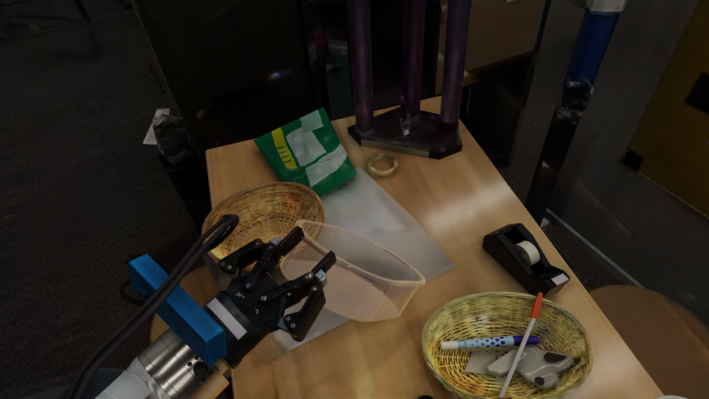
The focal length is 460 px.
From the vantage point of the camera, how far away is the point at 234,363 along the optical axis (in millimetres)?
487

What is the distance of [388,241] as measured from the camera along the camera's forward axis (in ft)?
2.841

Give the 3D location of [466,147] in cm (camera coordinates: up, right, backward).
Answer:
(11.6, 25.1, -103.4)

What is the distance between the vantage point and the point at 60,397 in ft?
1.164

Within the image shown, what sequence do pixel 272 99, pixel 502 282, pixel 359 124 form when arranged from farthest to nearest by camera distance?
1. pixel 272 99
2. pixel 359 124
3. pixel 502 282

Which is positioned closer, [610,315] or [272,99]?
[610,315]

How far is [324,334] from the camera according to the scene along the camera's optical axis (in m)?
0.748

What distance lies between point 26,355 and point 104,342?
184.1cm

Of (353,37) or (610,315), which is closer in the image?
(353,37)

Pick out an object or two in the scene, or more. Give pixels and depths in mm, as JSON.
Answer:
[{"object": "white pen", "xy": [539, 298], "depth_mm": 691}, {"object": "light yellow basket", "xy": [443, 313], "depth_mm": 704}, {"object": "black tape dispenser", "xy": [510, 251], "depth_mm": 769}]

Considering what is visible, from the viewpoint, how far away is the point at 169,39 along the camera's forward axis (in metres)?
1.295

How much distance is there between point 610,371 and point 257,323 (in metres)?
0.531

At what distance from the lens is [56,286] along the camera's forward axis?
198.2cm

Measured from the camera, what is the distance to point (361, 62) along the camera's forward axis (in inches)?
36.23

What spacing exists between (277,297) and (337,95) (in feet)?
4.036

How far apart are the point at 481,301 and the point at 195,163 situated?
1385mm

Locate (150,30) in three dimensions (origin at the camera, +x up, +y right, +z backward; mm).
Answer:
(464, -558, -1262)

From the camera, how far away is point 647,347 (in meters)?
1.020
